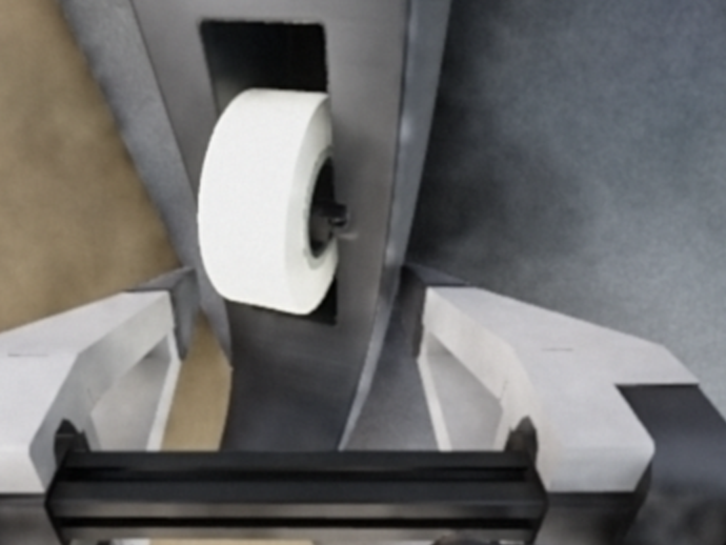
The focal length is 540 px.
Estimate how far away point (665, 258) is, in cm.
14.5
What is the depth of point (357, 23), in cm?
9.4
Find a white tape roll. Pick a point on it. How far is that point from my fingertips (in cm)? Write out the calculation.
Where the fingertips would meet: pixel (298, 276), depth ≈ 16.5 cm
White tape roll: pixel (246, 197), depth ≈ 10.6 cm
Ahead = object depth - fingertip depth = 10.6 - 16.5 = -5.9 cm
Right of the fingertips ≈ -1.1 cm
Down from the fingertips ≈ -1.3 cm
Distance = √(ahead² + right² + down²) = √((-5.9)² + (-1.1)² + (-1.3)²) = 6.1 cm
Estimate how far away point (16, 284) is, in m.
0.14
